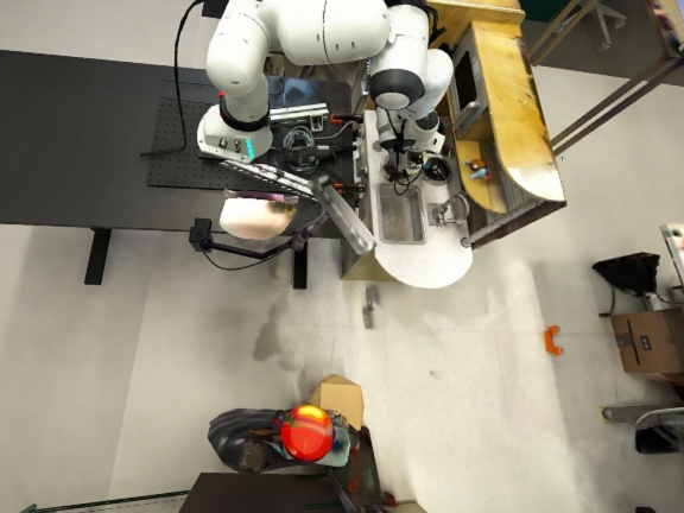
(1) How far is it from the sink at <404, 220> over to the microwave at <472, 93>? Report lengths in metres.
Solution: 0.49 metres
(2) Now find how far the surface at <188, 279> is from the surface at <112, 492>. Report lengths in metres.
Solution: 0.94 metres
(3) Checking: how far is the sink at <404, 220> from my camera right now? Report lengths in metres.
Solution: 1.40 metres
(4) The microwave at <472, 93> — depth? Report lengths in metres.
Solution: 1.11 metres
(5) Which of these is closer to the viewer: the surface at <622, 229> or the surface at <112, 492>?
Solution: the surface at <112, 492>
